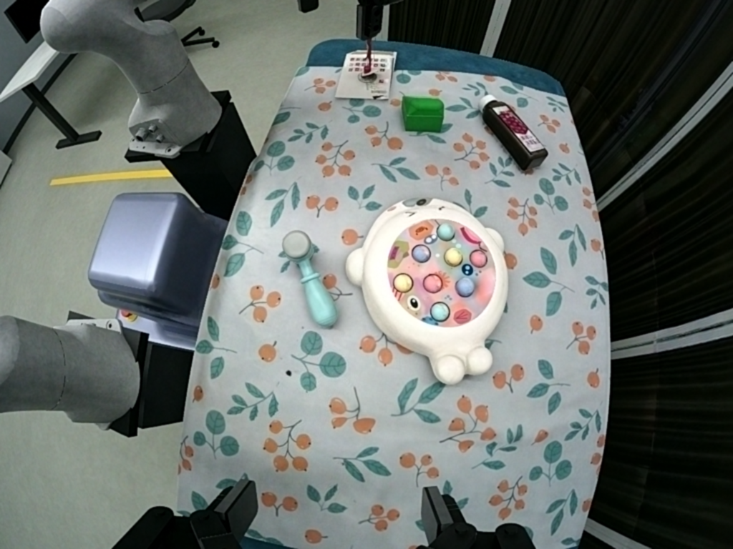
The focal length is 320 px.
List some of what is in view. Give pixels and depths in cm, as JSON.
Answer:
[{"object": "green toy block", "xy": [427, 116], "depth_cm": 49.4}, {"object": "dark brown bottle", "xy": [522, 155], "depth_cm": 48.1}, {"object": "light blue toy hammer", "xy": [317, 300], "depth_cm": 39.9}]

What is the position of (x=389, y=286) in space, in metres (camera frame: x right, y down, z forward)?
(0.028, 0.014, 0.390)

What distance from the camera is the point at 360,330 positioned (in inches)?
16.66

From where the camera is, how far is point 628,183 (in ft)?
2.66

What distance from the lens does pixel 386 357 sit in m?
0.41

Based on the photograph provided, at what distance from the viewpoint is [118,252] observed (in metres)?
0.46

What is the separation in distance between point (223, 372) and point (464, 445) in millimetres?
346

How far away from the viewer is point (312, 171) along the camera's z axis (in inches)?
19.73

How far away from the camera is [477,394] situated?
0.40m

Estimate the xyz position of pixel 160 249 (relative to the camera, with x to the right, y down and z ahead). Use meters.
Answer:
(-0.350, -0.042, 0.465)

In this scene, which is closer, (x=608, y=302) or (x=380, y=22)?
(x=380, y=22)

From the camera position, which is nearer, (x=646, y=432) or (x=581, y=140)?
(x=646, y=432)

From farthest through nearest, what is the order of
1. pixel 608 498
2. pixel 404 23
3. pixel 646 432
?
1. pixel 404 23
2. pixel 608 498
3. pixel 646 432

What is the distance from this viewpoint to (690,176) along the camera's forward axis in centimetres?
50.9

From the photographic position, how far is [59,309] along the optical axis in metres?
1.17

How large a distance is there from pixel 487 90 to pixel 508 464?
2.295ft

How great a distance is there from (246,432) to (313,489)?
0.389 feet

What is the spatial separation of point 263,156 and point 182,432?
0.47m
